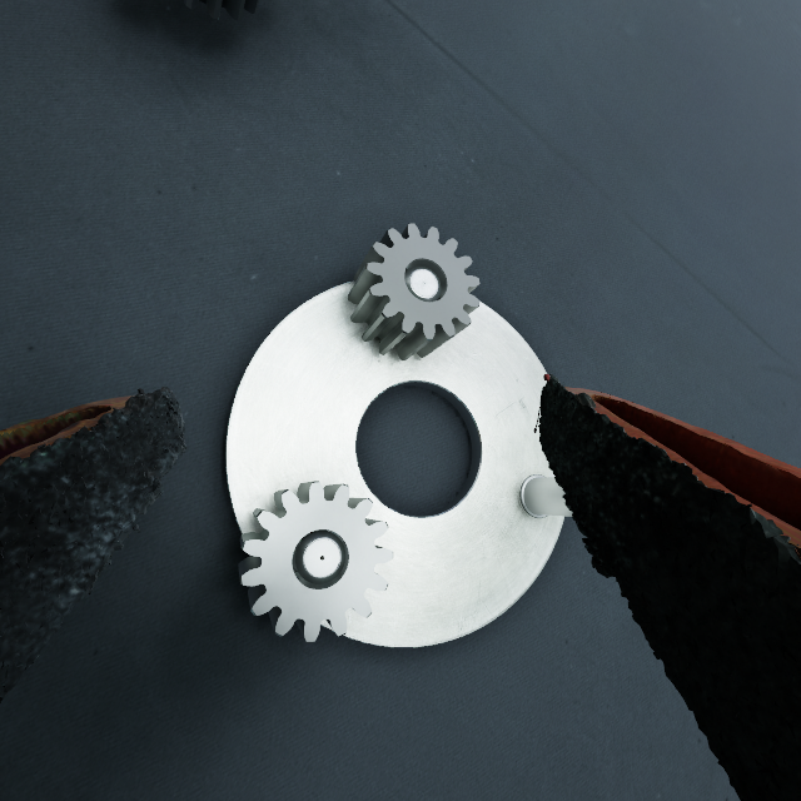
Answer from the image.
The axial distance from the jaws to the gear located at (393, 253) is 0.088 meters.
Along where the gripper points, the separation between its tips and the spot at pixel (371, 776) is 0.023 meters.
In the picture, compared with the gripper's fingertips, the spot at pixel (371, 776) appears lower.
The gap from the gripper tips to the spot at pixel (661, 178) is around 0.279 meters.
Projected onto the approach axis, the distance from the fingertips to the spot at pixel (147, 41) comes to 0.139 meters.
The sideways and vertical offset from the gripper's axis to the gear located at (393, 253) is 0.005 meters right and 0.025 meters up.
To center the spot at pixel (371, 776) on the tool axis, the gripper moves 0.003 meters left and 0.135 meters down.
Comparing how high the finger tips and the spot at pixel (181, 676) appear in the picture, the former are higher.
